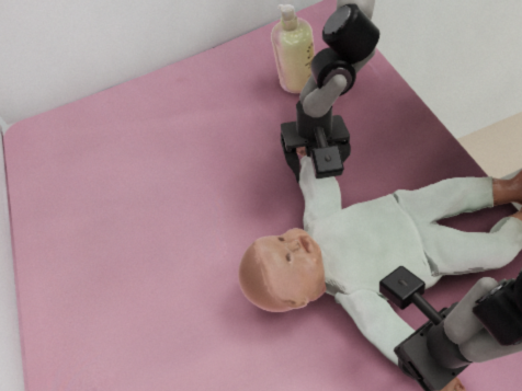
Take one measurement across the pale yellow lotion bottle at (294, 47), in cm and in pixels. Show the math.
Real size ≈ 7.6 cm
Endpoints: (274, 50), (313, 45)
Apparent size = √((313 − 274)² + (50 − 45)²) = 39 px
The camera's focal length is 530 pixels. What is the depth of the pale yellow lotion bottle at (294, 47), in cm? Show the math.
Distance from the camera = focal length × real size ÷ apparent size = 530 × 7.6 ÷ 39 = 103.3 cm
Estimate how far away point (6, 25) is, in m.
1.043
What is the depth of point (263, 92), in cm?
111.3
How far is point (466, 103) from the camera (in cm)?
175.5
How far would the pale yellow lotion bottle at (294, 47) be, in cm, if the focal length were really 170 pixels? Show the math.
Distance from the camera = focal length × real size ÷ apparent size = 170 × 7.6 ÷ 39 = 33.1 cm
